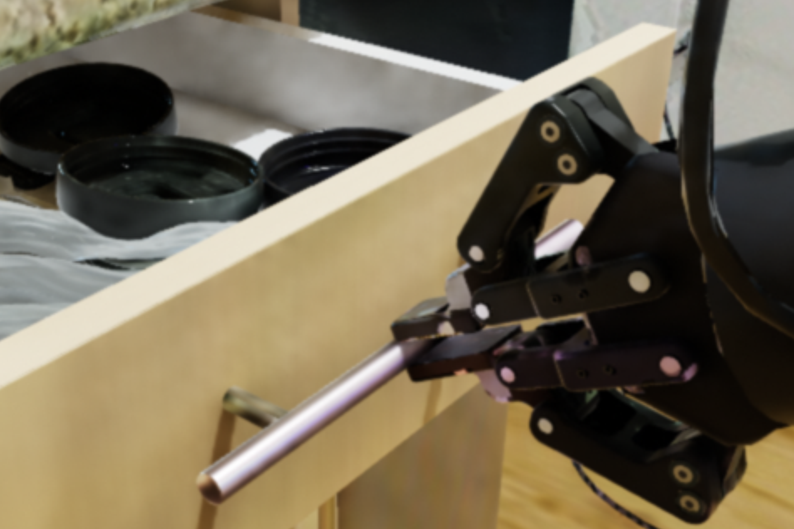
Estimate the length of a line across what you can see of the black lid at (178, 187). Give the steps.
Real size: about 9.1 cm
Endpoints: (57, 187), (262, 187)
Size in pixels = 262 - 57 = 205 px
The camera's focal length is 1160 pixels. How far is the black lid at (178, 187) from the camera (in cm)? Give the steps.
Distance = focal length * real size / size in pixels = 1160 * 9.1 / 205 = 51.5 cm
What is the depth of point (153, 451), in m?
0.34
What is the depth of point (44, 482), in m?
0.31
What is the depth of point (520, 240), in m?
0.34
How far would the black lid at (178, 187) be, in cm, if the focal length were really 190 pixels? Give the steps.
Distance = focal length * real size / size in pixels = 190 * 9.1 / 205 = 8.4 cm
